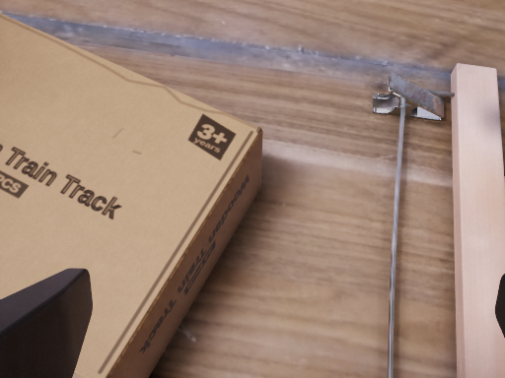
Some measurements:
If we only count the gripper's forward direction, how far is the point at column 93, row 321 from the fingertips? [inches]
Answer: 3.9 in ahead.
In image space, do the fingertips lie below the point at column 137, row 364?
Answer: No.
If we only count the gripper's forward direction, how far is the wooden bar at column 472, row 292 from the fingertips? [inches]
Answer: 6.1 in ahead.
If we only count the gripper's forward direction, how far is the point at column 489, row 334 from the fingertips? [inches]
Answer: 5.5 in ahead.
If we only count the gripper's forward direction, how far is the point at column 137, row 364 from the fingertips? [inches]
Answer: 4.4 in ahead.
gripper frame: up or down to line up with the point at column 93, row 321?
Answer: Go down.
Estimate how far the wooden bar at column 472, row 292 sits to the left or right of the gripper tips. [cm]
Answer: 11.3 cm right, roughly.
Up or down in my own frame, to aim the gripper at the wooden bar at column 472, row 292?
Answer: Move the gripper down.
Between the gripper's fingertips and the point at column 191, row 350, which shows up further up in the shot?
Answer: The gripper's fingertips are further up in the shot.
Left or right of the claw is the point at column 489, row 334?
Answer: Right!
